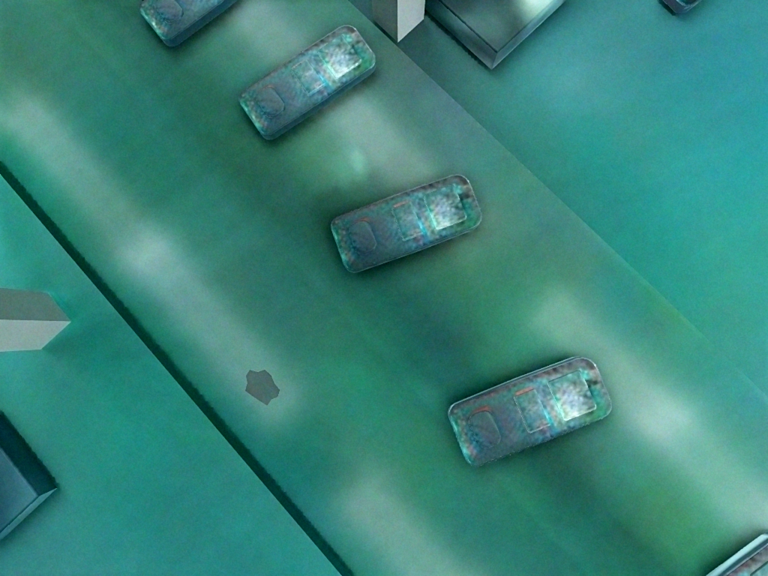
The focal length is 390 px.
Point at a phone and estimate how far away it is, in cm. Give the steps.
Position in the image: (270, 96)
Edge pixels: (251, 119), (367, 42)
Apparent size = sqrt((367 - 251)**2 + (119 - 42)**2) = 139 px
Real size ~ 11.6 cm
Depth = focal length * real size / apparent size = 390 * 11.6 / 139 = 32.5 cm
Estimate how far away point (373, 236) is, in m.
0.301
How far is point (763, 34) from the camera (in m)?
0.332
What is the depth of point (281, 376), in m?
0.306
